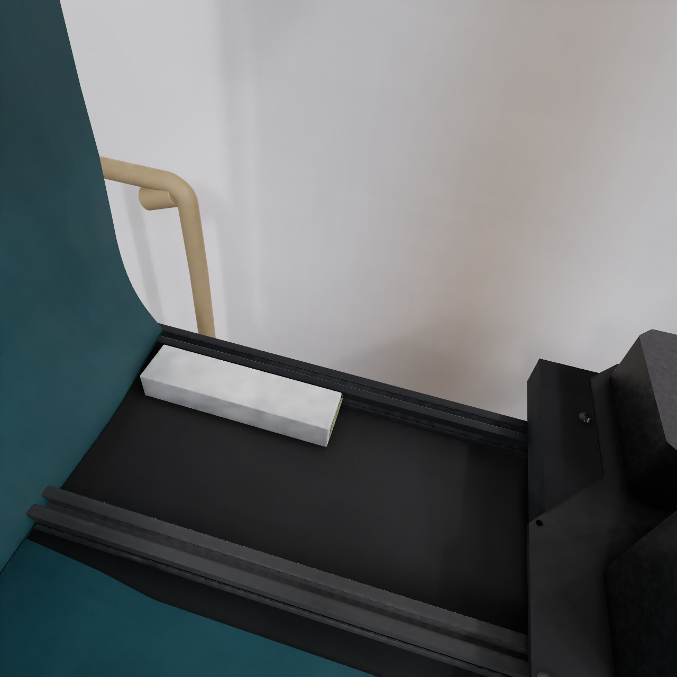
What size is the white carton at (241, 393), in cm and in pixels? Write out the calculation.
Actual span ≈ 14.6 cm
Opposite edges: (146, 366), (335, 420)
Span in the image = sqrt((335 - 146)^2 + (420 - 366)^2) = 197 px
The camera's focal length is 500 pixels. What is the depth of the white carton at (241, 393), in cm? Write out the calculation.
Distance = focal length * actual span / span in the image = 500 * 14.6 / 197 = 37.1 cm
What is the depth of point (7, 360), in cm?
28.4
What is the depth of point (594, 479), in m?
0.312
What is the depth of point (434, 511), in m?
0.336
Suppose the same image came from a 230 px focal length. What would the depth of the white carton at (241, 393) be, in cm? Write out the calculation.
Distance = focal length * actual span / span in the image = 230 * 14.6 / 197 = 17.0 cm
